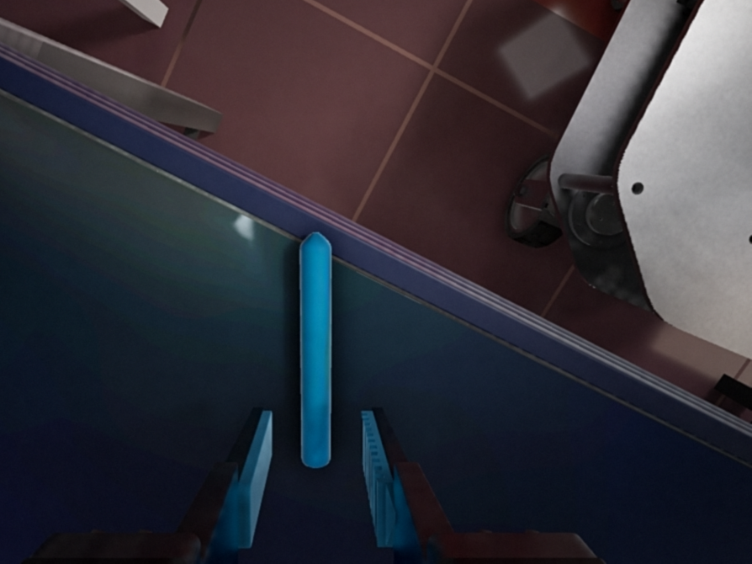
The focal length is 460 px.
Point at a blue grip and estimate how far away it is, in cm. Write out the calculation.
Position in the image: (318, 390)
Opposite edges: (315, 232), (315, 467)
Size in the image = 467 − 232 = 235 px
Real size ≈ 9.5 cm
Depth = focal length × real size / size in the image = 460 × 9.5 / 235 = 18.6 cm
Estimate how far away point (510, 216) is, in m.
0.836
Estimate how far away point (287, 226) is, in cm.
18.2
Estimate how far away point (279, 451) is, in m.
0.199
